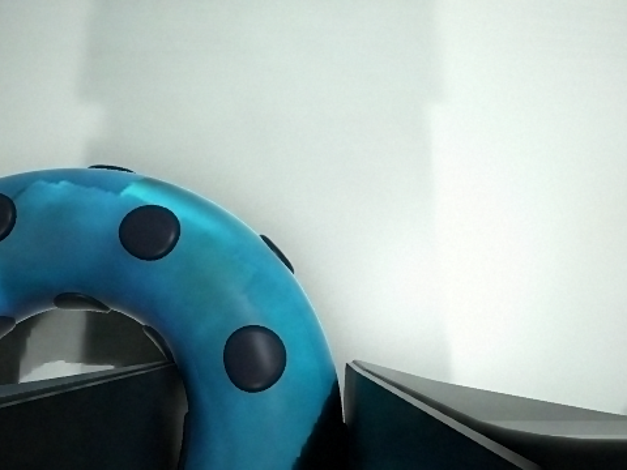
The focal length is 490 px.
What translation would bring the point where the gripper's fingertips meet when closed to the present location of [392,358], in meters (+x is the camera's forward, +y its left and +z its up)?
(0.023, -0.028, -0.002)

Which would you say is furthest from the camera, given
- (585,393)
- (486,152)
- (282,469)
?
(486,152)

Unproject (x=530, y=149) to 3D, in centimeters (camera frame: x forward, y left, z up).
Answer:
(13.5, -5.9, 2.3)

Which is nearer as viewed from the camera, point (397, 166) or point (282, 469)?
point (282, 469)

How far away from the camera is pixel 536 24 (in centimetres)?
15.1

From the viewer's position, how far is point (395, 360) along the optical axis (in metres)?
0.114

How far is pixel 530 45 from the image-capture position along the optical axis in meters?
0.148

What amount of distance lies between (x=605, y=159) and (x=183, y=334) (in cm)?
12.0

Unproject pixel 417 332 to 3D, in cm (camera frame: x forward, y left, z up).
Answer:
(11.7, -2.4, -2.3)

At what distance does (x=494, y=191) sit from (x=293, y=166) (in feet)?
0.175

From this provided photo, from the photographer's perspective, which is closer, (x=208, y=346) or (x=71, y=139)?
(x=208, y=346)

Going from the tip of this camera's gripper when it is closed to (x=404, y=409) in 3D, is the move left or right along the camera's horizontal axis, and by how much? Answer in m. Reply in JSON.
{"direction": "right", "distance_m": 0.018}

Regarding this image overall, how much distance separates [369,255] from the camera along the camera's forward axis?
0.123 m

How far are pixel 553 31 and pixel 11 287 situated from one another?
0.157 m

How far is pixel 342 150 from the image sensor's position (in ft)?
0.436

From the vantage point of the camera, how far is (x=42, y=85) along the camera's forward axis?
0.448 feet

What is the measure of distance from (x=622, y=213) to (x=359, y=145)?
7.1 centimetres

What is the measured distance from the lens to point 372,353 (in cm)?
11.4

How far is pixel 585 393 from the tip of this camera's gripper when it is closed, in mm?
76

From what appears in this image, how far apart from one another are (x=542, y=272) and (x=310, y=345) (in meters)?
0.072

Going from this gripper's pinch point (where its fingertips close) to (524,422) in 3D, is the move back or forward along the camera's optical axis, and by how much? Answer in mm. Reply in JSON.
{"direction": "back", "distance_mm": 62}

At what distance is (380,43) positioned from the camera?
0.146 meters

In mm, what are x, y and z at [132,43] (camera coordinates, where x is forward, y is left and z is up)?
(143, 53, 56)

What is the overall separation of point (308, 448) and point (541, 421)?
5.1 cm

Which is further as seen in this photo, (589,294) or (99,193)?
(589,294)

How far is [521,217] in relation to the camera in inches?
5.04

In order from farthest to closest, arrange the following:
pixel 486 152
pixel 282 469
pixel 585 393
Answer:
pixel 486 152 → pixel 585 393 → pixel 282 469
